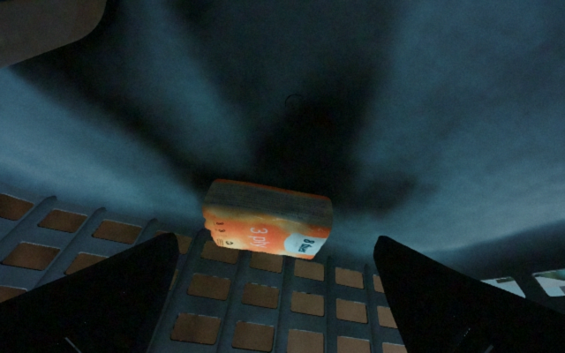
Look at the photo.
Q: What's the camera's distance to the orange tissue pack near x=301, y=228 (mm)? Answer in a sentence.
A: The distance from the camera to the orange tissue pack near x=301, y=228 is 96 millimeters.
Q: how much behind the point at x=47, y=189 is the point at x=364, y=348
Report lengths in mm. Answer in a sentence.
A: The depth gap between the point at x=47, y=189 and the farther point at x=364, y=348 is 97 millimeters.
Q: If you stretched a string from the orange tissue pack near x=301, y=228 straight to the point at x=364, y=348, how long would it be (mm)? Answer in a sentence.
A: The vector from the orange tissue pack near x=301, y=228 to the point at x=364, y=348 has a length of 241 millimeters.
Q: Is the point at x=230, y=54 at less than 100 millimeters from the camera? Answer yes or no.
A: Yes
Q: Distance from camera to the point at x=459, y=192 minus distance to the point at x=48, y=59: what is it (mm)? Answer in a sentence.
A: The point at x=459, y=192 sits deeper in the scene than the point at x=48, y=59, by 30 millimeters.
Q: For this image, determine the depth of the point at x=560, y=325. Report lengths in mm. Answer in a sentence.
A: In camera coordinates, the point at x=560, y=325 has a depth of 37 millimeters.
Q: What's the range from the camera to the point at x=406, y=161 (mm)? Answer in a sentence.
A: The point at x=406, y=161 lies at roughly 84 millimeters from the camera.
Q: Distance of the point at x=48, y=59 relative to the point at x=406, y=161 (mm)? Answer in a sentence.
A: The real-world distance between the point at x=406, y=161 and the point at x=48, y=59 is approximately 150 millimeters.
